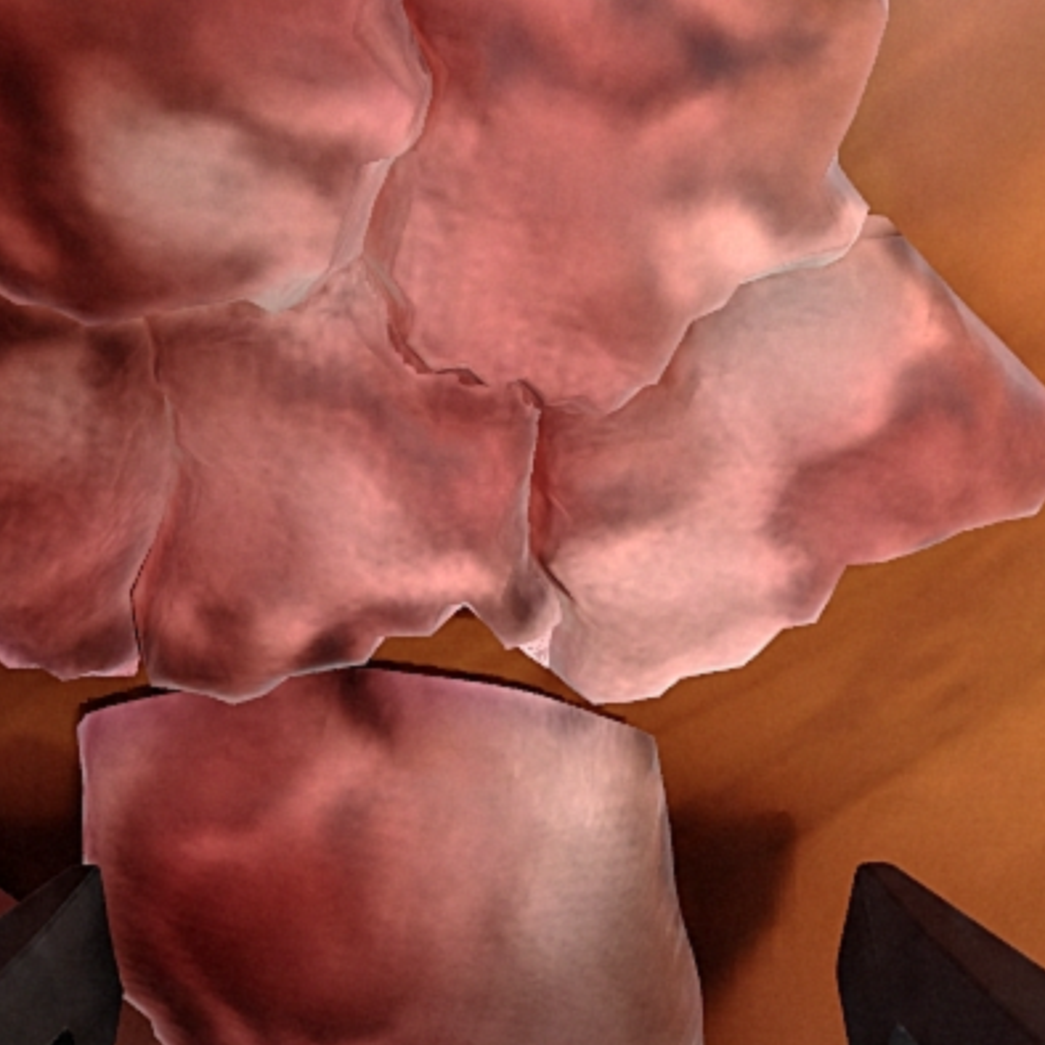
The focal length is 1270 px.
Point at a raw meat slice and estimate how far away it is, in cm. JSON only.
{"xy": [301, 839], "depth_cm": 10.7}
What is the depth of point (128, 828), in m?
0.109
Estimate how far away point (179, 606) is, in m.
0.100
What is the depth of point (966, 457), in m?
0.093
